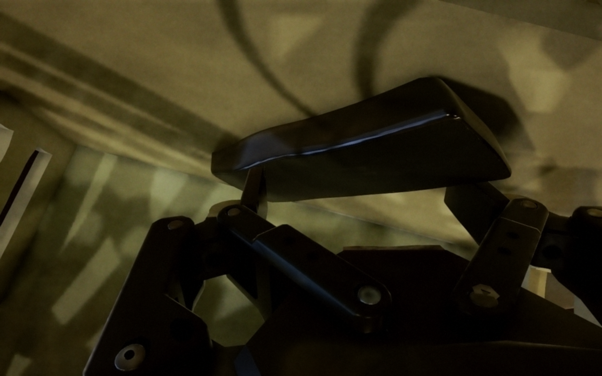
Of the dark rectangular block at (377,130) and the surface at (257,188), the shallower in depth is the dark rectangular block at (377,130).
The vector from the dark rectangular block at (377,130) to the surface at (114,359) has a length of 3.7 inches.
The camera sees the surface at (365,350) at a depth of 2.8 inches.
The camera is separated from the surface at (10,160) by 9.4 inches.
